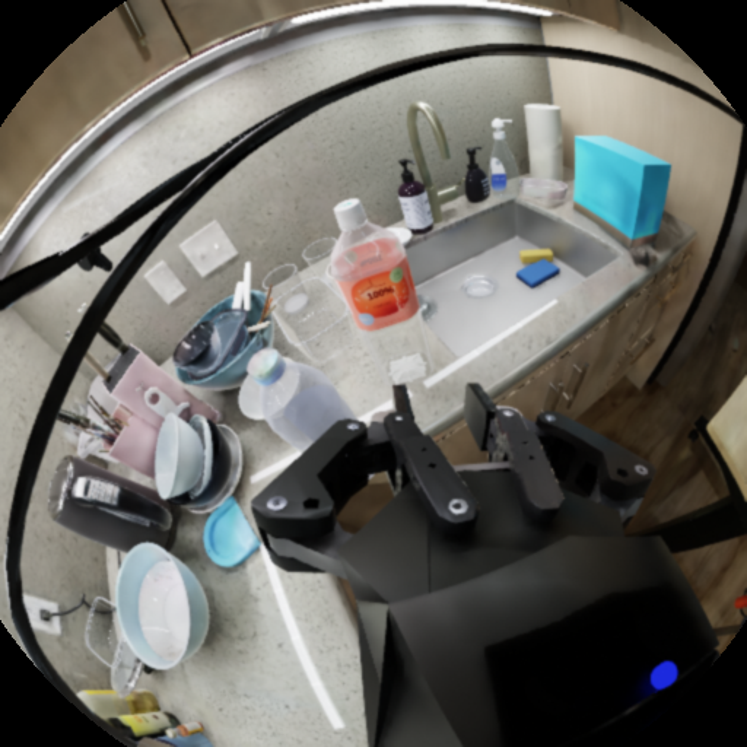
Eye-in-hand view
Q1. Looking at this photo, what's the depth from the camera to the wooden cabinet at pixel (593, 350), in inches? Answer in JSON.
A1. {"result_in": 25.5}

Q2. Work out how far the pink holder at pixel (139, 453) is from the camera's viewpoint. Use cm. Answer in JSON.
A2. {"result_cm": 45.5}

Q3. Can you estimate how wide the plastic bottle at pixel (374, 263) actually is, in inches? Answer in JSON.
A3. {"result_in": 3.4}

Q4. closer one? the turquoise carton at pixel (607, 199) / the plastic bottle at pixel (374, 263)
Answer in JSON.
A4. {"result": "plastic bottle"}

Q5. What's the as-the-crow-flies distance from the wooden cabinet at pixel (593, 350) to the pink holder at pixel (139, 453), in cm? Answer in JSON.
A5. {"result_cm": 104.4}

